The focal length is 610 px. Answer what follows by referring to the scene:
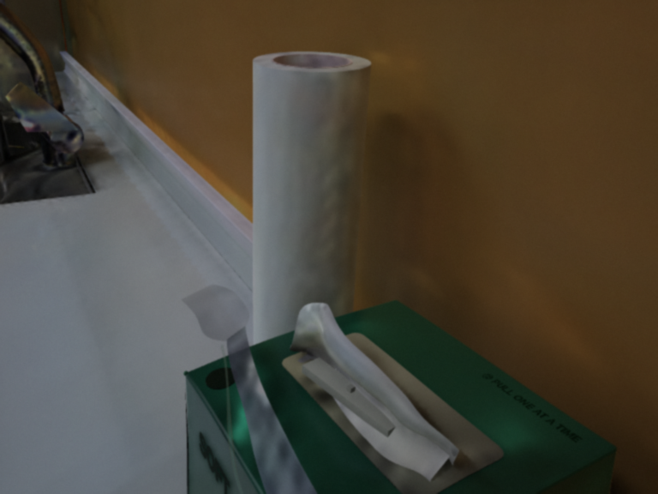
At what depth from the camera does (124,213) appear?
0.678 metres

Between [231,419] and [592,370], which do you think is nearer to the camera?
[231,419]

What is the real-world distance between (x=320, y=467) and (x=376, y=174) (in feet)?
0.720

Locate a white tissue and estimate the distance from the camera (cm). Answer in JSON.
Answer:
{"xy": [367, 413], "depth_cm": 19.9}

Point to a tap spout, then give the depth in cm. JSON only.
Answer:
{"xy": [17, 34], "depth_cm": 79.5}

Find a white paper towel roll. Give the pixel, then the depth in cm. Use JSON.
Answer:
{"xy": [291, 211], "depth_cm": 30.0}

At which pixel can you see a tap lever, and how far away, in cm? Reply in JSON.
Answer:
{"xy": [35, 115], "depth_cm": 75.4}

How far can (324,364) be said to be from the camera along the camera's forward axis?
0.731ft

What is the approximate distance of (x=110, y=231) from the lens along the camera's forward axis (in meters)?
0.631

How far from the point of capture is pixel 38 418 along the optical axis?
0.371 meters

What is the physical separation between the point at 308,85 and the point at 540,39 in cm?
9.9

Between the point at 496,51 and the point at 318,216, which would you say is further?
the point at 318,216

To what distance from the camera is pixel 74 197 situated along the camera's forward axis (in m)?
0.718

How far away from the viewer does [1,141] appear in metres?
0.886

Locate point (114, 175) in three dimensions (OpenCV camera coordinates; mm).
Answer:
(-280, -93, 798)

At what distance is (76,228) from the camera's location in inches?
25.03

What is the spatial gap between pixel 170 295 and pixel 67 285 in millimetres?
92

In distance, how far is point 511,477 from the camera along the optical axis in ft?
0.601

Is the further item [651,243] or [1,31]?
[1,31]

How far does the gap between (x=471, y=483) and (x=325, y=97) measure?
0.566ft

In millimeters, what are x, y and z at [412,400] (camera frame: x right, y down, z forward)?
(29, 53, 213)
